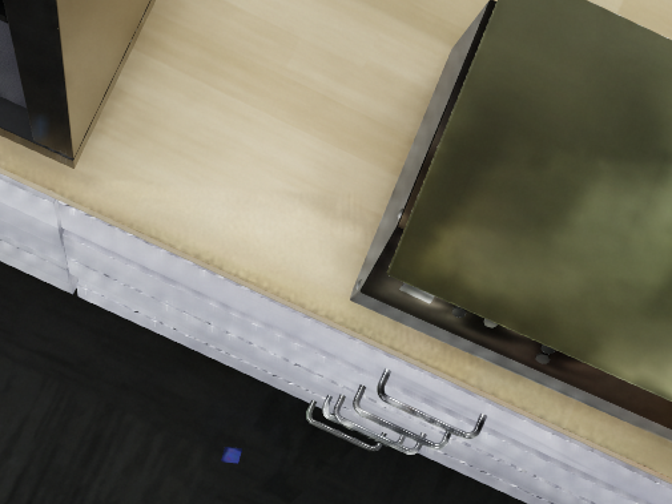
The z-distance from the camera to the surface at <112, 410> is 2.16 m.
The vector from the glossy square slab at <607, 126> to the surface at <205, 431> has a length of 1.07 m.
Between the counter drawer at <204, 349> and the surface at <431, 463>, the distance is 0.40 m.
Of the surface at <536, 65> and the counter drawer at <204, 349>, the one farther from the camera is the counter drawer at <204, 349>.
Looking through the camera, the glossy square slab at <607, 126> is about 1.24 m away.
